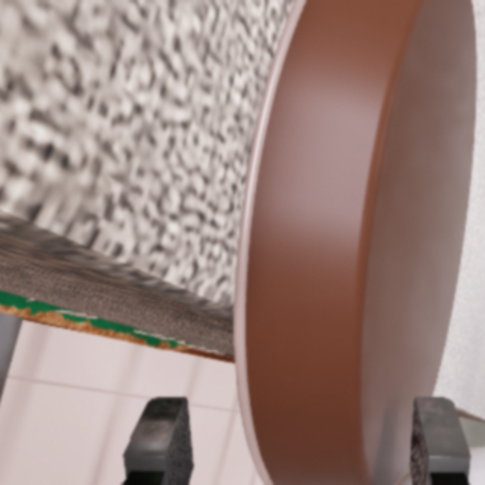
jaw tip to the point at (12, 308) distance (metres): 0.356
lateral correction for the point at (34, 312): left
jaw alignment to the point at (446, 3) (metres; count right and down as positive): (+0.033, -0.083)
